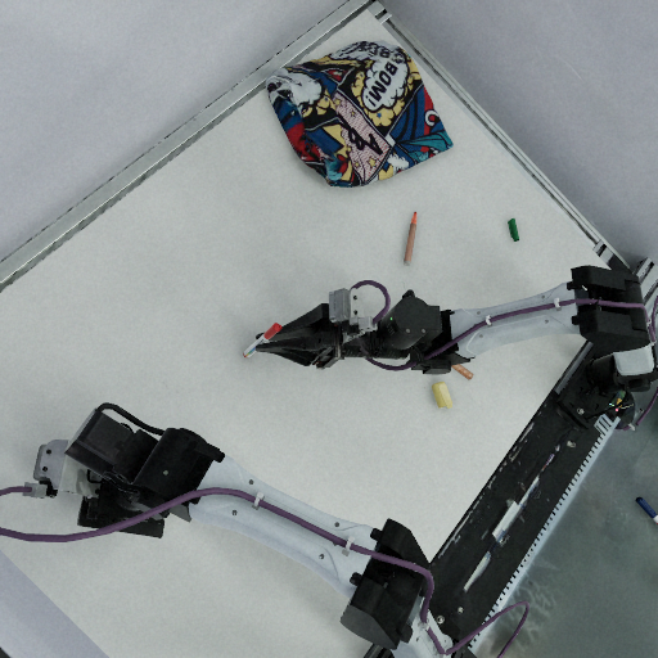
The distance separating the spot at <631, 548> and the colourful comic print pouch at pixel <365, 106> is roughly 0.9 metres.
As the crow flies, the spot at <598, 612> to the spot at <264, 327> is 0.7 metres.
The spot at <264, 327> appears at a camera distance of 1.3 metres.
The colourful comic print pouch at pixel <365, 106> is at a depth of 1.4 metres.
